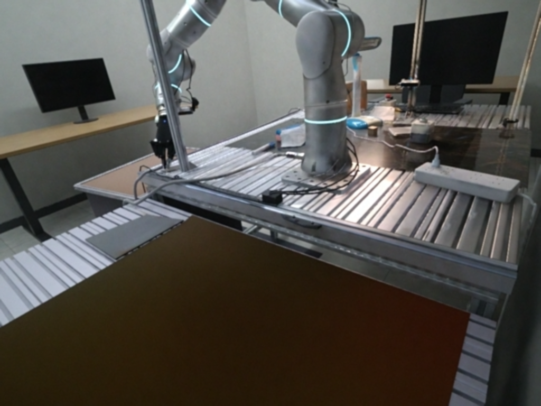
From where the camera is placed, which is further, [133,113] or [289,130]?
[133,113]

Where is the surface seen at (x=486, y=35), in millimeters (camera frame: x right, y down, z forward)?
(1087, -845, 1531)

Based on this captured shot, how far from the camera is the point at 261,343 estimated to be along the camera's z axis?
22.31 inches

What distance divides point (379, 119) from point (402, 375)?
1252mm

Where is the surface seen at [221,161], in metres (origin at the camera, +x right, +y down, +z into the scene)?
(-0.201, -0.169, 1.236)

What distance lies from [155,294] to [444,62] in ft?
6.09

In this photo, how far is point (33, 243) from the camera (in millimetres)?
2303

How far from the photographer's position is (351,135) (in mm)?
1388

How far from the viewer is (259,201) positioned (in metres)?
0.86

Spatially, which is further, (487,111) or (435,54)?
(435,54)

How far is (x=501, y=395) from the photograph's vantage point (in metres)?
0.72

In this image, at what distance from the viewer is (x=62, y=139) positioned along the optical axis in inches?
81.34

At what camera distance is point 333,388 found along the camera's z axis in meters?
0.48

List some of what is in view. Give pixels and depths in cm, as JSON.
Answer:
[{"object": "blue tissue pack", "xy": [292, 136], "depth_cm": 133.7}, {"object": "keyboard", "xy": [425, 108], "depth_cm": 164.4}, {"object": "flat grey sheet", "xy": [131, 237], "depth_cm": 94.7}, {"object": "white power strip", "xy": [444, 177], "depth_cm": 82.4}, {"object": "white button box", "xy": [427, 130], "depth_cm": 116.2}]

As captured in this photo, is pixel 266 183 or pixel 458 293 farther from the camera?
pixel 458 293

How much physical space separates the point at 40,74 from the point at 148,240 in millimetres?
2230

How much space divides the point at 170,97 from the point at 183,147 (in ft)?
0.59

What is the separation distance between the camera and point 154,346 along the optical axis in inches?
23.01
